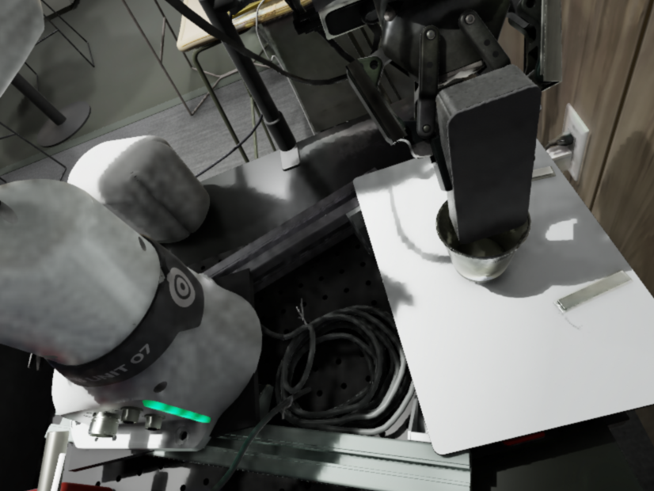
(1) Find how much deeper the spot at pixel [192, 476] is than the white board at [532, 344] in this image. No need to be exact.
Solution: ~7 centimeters
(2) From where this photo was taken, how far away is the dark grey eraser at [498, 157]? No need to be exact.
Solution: ~27 centimeters
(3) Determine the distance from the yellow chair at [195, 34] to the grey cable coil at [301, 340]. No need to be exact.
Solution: ~80 centimeters
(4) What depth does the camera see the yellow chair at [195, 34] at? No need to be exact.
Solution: ~94 centimeters
